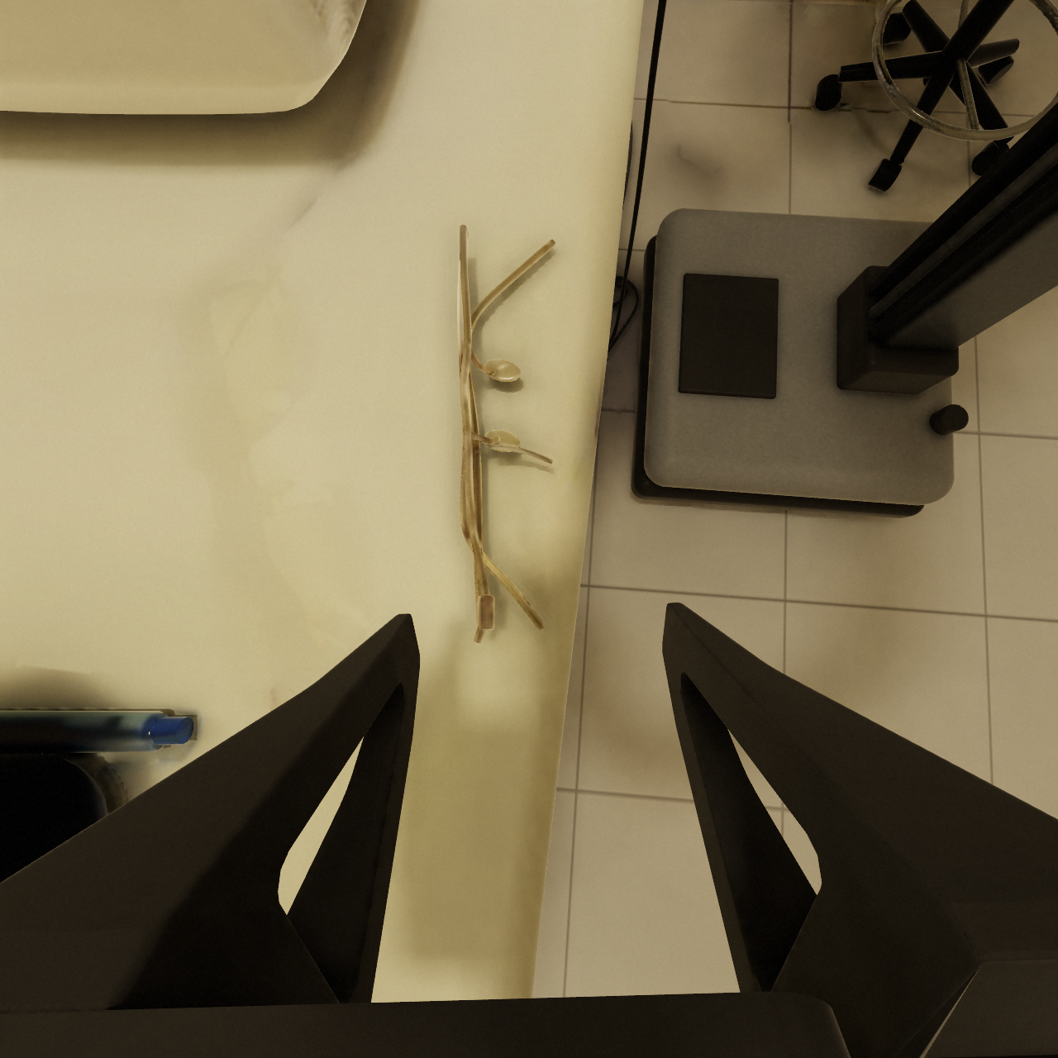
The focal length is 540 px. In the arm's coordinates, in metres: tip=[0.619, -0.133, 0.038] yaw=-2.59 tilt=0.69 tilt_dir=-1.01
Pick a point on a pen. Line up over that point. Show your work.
Pen: pixel (21, 732)
Going straight down, the gripper lands at: (540, 622)
Offset right in the image ≈ -0.153 m
Offset up in the image ≈ -0.026 m
Image right, in the arm's axes = (cos(yaw), sin(yaw)) = (cos(-2.59), sin(-2.59)) = (-0.852, -0.524)
Image up, in the arm's axes = (-sin(yaw), cos(yaw)) = (0.524, -0.852)
Move = offset right × image right + offset up × image up = -0.153 × (-0.852, -0.524) + (-0.026) × (0.524, -0.852) = (0.117, 0.102) m
New position = tip + move = (0.619, -0.133) + (0.117, 0.102) = (0.736, -0.031) m
Distance to move = √(0.117² + 0.102²) = 0.155 m
Lined up before moving (within 0.02 m)? 0.155 ≥ 0.02, so no
